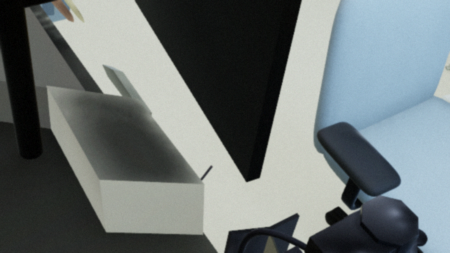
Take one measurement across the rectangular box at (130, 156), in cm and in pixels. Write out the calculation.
Physical size ≈ 16.4 cm
Opposite edges: (80, 184), (167, 137)
Size in the image = sqrt((167 - 80)^2 + (184 - 137)^2) = 99 px
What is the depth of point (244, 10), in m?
0.749
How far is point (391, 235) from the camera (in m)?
1.123
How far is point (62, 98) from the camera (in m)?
0.951
